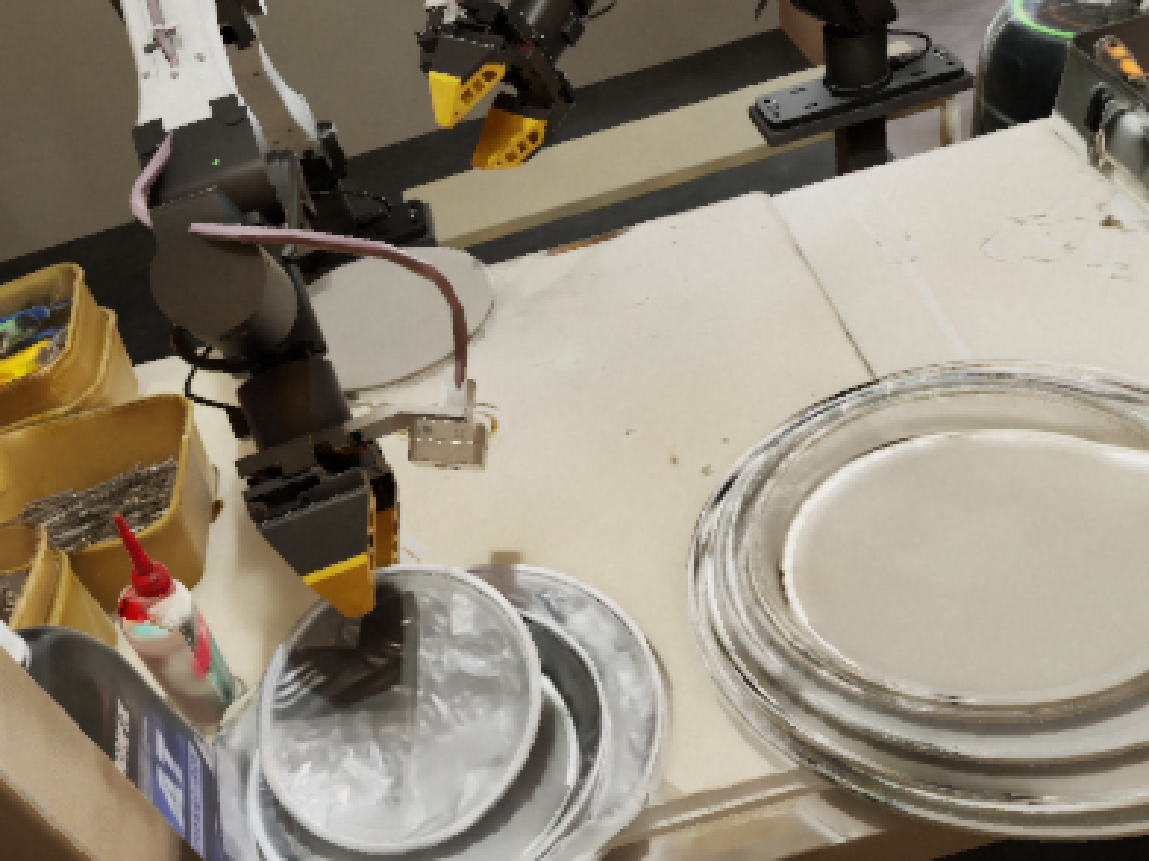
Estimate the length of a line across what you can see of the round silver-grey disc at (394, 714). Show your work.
Actual span ≈ 16.6 cm
Edges: (292, 816), (508, 601)
Apparent span = √((508 - 292)² + (816 - 601)²) = 305 px
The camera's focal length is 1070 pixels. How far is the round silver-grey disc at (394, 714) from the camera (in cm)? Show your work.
Distance from the camera = focal length × actual span / apparent span = 1070 × 16.6 / 305 = 58.2 cm
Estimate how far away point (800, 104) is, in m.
1.085
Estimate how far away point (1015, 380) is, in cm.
71.8
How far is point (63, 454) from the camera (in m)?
0.852
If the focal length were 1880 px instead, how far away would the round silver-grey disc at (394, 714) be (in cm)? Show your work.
Distance from the camera = focal length × actual span / apparent span = 1880 × 16.6 / 305 = 102.3 cm
